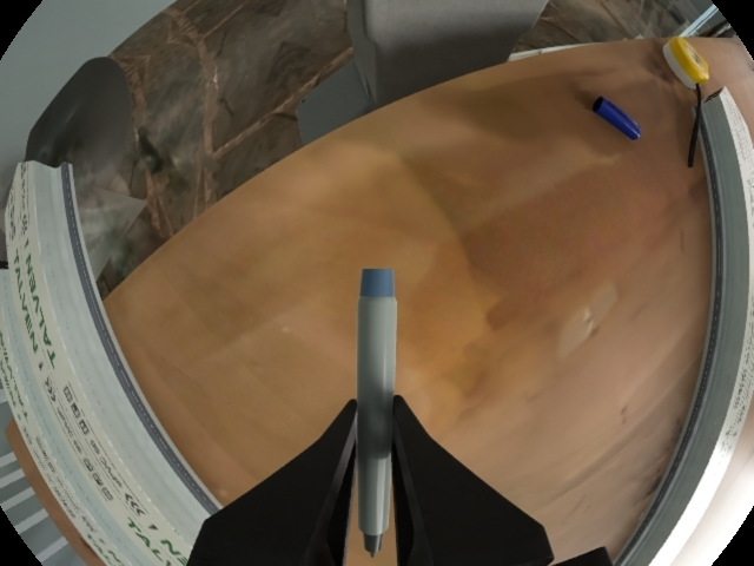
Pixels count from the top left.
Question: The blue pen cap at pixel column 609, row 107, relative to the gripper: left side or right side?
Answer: right

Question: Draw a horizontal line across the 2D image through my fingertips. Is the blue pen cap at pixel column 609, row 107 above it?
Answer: yes

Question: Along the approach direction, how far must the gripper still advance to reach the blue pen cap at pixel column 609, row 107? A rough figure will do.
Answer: 0.09 meters

